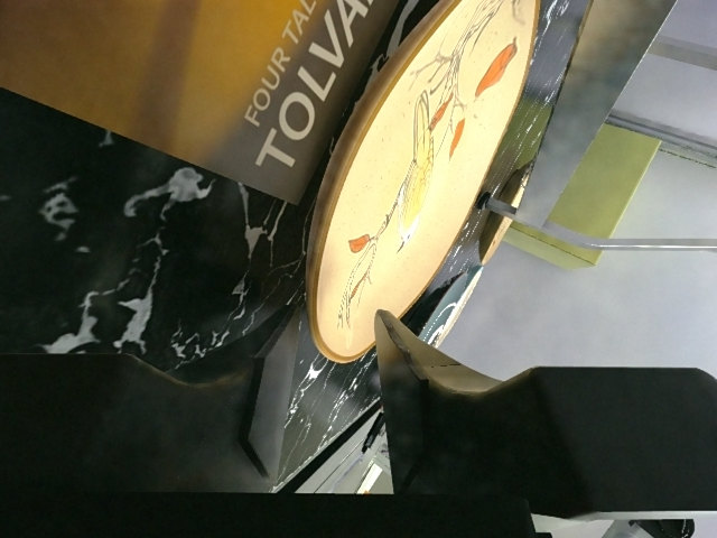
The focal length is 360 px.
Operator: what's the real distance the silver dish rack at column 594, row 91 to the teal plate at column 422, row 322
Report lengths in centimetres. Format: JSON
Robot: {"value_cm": 25.0}
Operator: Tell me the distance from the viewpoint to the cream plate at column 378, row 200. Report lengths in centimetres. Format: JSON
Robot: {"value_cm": 16.8}
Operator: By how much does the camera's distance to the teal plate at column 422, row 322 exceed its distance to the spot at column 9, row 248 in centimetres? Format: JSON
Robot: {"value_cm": 31.9}
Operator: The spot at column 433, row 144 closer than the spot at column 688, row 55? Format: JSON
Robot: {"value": true}
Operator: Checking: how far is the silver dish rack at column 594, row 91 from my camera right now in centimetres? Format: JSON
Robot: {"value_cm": 20.1}
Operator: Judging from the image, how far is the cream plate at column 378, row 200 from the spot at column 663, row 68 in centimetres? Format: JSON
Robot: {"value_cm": 82.4}
